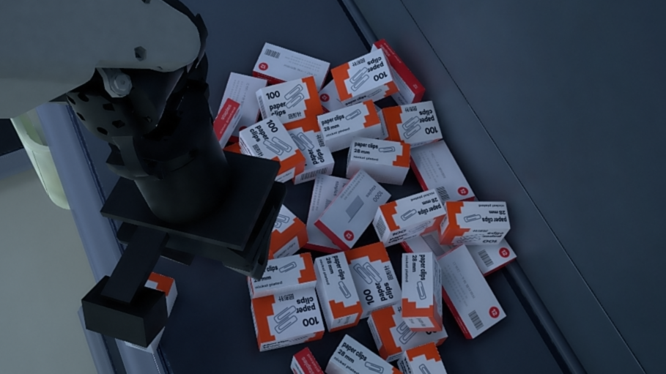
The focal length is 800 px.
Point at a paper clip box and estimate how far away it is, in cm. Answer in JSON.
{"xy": [472, 229], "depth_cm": 66.3}
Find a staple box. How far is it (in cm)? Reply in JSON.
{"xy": [335, 222], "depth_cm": 67.6}
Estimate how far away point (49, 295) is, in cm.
157.1
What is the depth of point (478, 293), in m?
0.66
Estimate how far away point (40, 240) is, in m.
1.63
